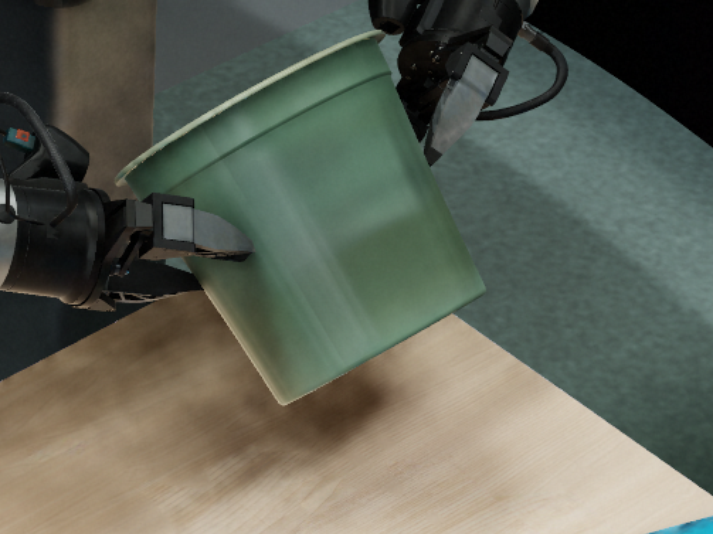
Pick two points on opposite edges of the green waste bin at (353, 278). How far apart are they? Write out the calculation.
True size ≈ 19.8 cm
Edges: (241, 93), (385, 351)
Size in pixels = √((385 - 241)² + (351 - 93)²) = 295 px
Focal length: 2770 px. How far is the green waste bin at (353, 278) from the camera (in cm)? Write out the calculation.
Depth = focal length · true size / size in pixels = 2770 · 19.8 / 295 = 185.9 cm
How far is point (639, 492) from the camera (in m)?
2.012
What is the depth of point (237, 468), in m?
2.007
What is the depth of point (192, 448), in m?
2.021
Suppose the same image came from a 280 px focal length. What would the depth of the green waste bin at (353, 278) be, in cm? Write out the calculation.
Depth = focal length · true size / size in pixels = 280 · 19.8 / 295 = 18.8 cm
